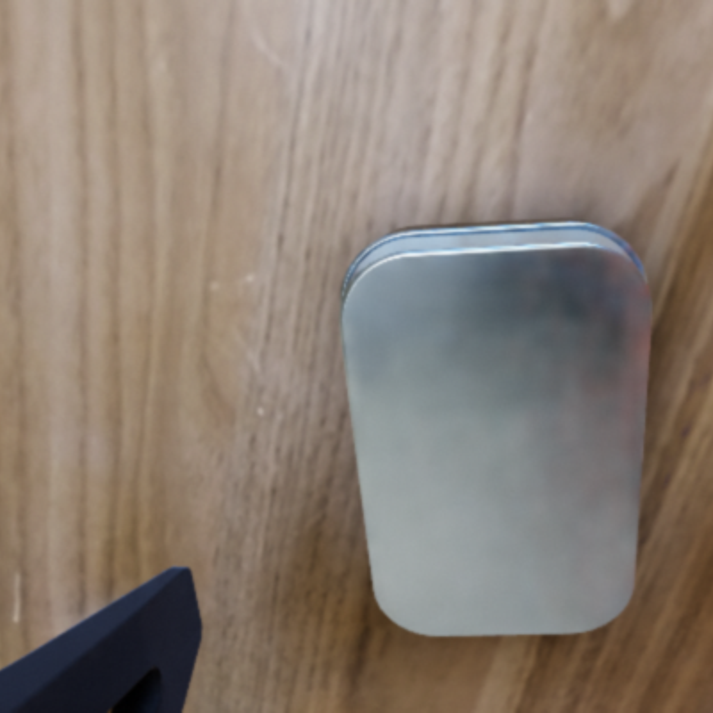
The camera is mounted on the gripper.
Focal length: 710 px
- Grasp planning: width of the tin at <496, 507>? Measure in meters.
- 0.060 meters
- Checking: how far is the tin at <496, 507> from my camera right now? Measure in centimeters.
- 15.4 centimeters
